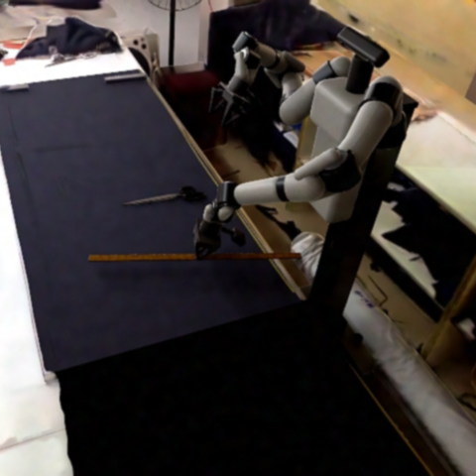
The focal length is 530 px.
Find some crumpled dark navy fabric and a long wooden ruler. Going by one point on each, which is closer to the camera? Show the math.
Crumpled dark navy fabric: at (88, 36), depth ≈ 273.0 cm
Long wooden ruler: at (154, 257), depth ≈ 151.9 cm
Depths: 151.9 < 273.0
Closer to the camera: long wooden ruler
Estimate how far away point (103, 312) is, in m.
1.438
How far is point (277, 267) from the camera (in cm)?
159.3
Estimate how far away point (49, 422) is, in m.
1.226
